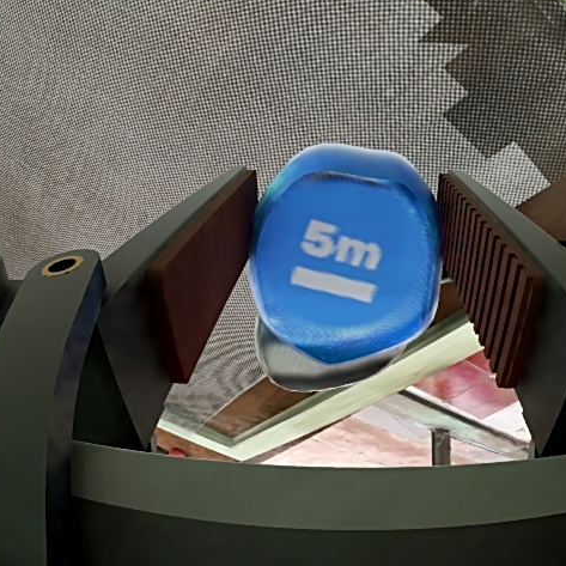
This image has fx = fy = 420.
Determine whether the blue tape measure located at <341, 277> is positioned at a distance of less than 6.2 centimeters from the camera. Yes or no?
No
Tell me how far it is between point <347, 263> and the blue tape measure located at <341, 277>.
Best guess: 0.4 centimeters.
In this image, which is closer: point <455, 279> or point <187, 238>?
I'd say point <187, 238>.
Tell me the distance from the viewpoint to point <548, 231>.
That's 26.9 centimeters.
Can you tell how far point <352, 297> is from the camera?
It's about 11.4 centimeters away.
